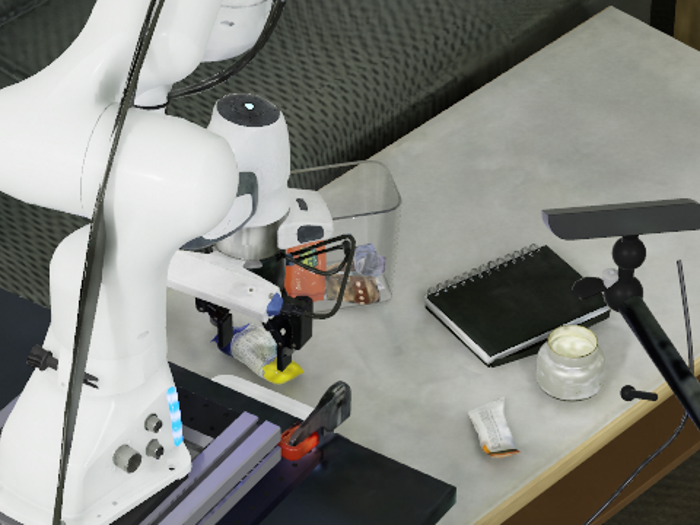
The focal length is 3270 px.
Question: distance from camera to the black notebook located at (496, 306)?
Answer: 12.9 feet

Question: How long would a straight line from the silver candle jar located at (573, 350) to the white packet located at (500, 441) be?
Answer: 0.5 feet

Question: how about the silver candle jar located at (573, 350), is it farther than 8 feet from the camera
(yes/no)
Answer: yes

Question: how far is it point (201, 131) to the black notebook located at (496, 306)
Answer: 3.3 feet

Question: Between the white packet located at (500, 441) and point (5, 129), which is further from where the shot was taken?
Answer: the white packet located at (500, 441)

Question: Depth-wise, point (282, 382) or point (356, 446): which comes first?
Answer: point (356, 446)

